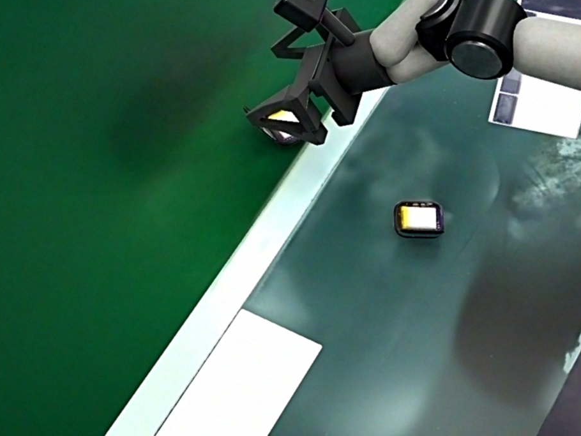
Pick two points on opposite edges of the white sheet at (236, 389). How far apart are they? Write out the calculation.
Actual size ≈ 8.6 cm
Edge pixels: (202, 366), (278, 417)
Size in the image = √((278 − 202)² + (417 − 366)²) = 92 px
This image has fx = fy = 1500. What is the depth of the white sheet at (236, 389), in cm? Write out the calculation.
Depth = focal length × actual size / size in the image = 1500 × 8.6 / 92 = 140.2 cm
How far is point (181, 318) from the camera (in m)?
1.41
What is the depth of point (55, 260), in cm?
144.9
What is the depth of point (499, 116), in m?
1.57
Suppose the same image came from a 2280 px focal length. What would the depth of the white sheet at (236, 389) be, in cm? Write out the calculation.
Depth = focal length × actual size / size in the image = 2280 × 8.6 / 92 = 213.1 cm
